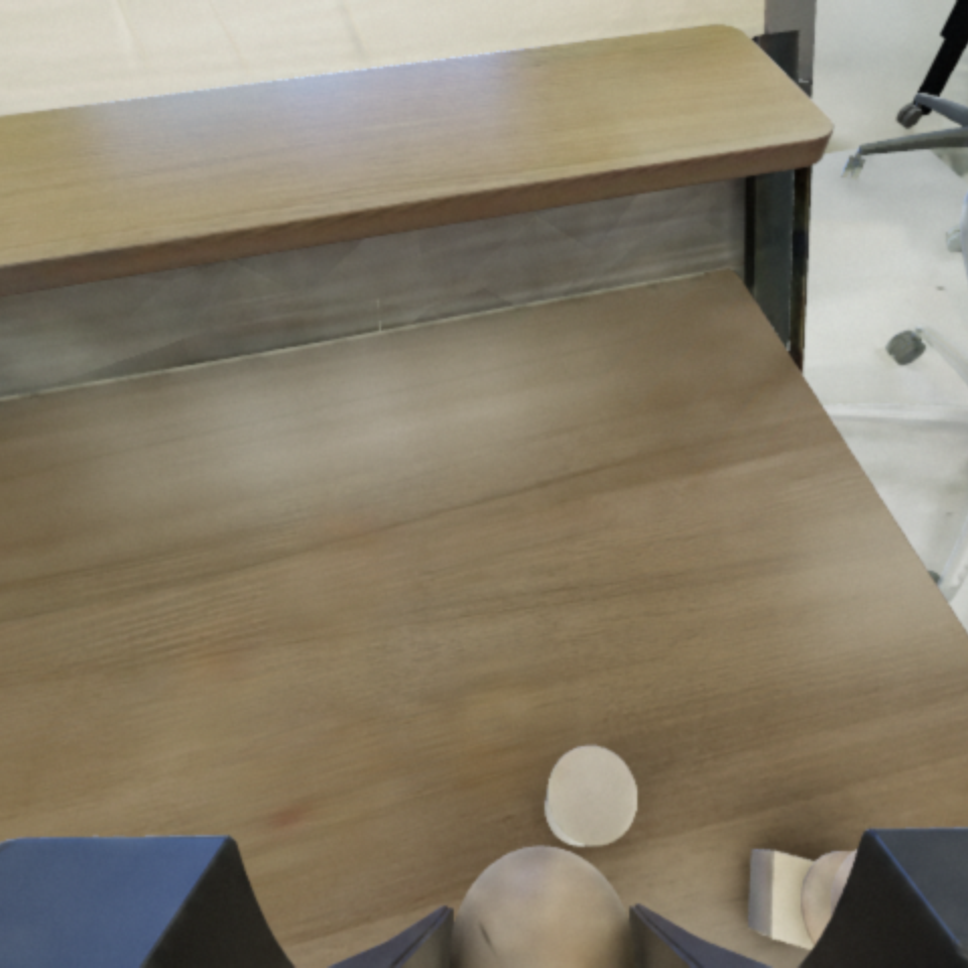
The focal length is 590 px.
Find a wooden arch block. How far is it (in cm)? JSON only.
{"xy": [779, 900], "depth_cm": 22.7}
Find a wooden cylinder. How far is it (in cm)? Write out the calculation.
Position in the image: (589, 817)
Opposite edges: (546, 796), (637, 796)
Size in pixels = 637 - 546 = 91 px
Actual size ≈ 3.0 cm
Distance from the camera = focal length * actual size / size in pixels = 590 * 3.0 / 91 = 19.5 cm
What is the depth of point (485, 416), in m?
0.387
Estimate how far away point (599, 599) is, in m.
0.321
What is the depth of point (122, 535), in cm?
34.5
